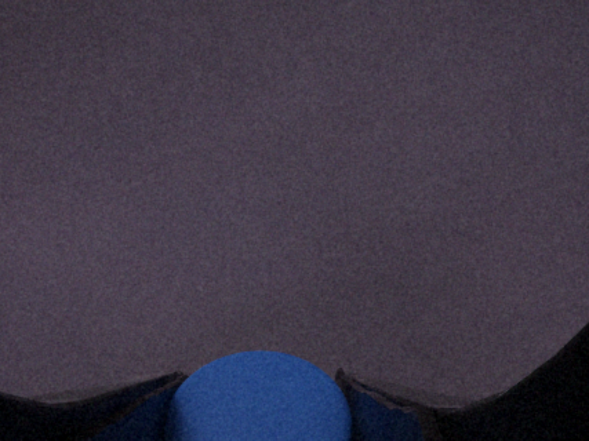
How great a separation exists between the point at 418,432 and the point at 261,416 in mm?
44

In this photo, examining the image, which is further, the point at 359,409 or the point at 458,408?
the point at 359,409

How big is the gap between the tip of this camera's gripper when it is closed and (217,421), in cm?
2.4

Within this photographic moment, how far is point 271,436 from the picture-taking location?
98 millimetres

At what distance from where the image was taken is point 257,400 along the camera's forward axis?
10.4 centimetres

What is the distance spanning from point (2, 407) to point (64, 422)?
0.046 feet

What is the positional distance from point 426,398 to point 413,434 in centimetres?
1.3

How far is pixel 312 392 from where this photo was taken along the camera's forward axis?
0.346ft

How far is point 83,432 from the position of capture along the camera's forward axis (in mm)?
65

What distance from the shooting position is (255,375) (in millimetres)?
109

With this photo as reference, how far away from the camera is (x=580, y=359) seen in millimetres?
36

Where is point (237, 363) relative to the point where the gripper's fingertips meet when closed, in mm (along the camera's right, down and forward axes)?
(-4, -3, -11)

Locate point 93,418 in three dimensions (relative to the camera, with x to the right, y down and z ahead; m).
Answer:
(-0.023, 0.023, 0.069)

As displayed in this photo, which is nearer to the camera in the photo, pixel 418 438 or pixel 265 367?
pixel 418 438

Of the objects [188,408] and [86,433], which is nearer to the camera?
[86,433]

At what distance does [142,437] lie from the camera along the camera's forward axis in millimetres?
85

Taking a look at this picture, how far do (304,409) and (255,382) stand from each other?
0.010 metres

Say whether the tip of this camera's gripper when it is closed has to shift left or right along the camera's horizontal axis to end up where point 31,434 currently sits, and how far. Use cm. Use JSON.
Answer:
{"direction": "left", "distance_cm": 1.7}

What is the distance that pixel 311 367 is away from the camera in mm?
110

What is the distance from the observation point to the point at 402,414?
0.228 ft

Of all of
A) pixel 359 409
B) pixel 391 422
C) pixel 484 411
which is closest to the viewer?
pixel 484 411

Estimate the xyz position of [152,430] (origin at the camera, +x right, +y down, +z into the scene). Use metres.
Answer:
(-0.021, 0.032, 0.090)

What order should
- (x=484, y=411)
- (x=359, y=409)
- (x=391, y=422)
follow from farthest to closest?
(x=359, y=409), (x=391, y=422), (x=484, y=411)

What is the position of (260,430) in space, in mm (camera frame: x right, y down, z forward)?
(-6, 34, 99)
